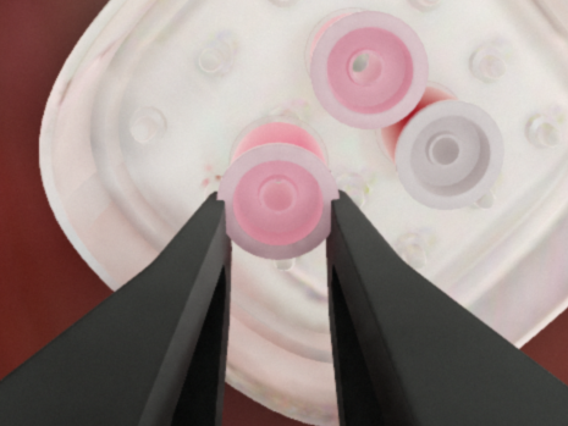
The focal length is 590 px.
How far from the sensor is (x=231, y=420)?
175mm

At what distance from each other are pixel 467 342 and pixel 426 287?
1.4cm

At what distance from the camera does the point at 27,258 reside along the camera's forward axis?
155 mm

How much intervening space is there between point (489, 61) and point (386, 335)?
0.281 feet

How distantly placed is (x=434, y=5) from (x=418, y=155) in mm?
37

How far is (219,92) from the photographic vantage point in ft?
0.45

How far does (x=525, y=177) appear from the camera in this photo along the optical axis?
0.14 metres

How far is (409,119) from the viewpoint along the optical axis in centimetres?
11.2

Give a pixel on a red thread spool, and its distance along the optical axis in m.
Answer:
[452,151], 0.121 m

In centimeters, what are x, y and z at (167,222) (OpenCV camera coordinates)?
(-2.9, 0.3, 14.7)

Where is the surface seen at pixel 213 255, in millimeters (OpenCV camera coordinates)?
(-11, 7, 93)

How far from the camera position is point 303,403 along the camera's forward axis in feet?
0.45

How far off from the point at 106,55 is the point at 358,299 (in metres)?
0.08

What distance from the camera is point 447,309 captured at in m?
0.07

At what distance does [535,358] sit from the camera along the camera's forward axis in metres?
0.17

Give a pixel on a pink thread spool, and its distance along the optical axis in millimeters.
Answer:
(291,160), 105 millimeters
